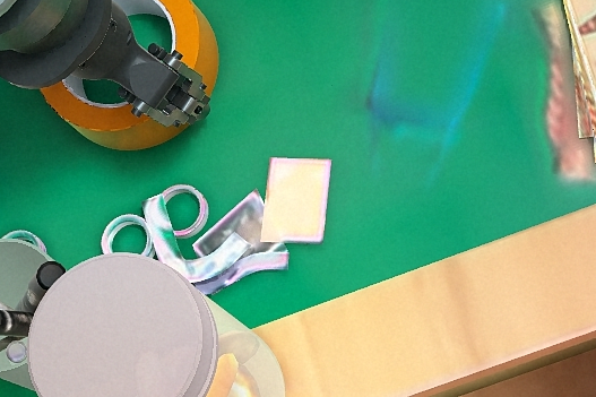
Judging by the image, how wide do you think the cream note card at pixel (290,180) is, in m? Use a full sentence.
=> For the cream note card at pixel (290,180), the width is 0.04 m.
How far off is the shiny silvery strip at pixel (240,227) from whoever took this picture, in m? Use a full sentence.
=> From where the picture was taken, the shiny silvery strip at pixel (240,227) is about 1.32 m away.
